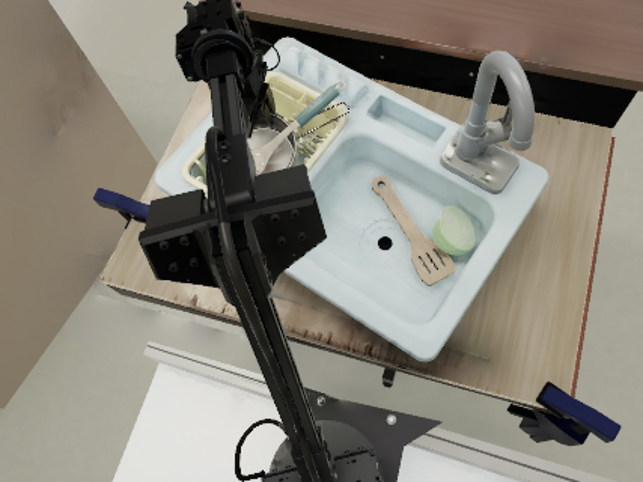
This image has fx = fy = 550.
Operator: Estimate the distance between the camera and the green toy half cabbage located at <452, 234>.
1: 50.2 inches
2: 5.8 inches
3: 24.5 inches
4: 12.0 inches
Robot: 3
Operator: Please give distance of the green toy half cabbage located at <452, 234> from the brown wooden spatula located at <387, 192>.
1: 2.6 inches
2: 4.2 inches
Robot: 2
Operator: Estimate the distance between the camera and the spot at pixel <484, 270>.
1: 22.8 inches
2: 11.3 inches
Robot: 1
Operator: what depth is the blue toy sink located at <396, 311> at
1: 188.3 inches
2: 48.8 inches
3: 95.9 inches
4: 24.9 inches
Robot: 4
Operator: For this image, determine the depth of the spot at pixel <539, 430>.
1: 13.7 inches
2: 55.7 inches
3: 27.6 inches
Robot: 3
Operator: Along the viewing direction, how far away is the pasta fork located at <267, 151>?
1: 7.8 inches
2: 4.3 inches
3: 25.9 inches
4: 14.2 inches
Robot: 3
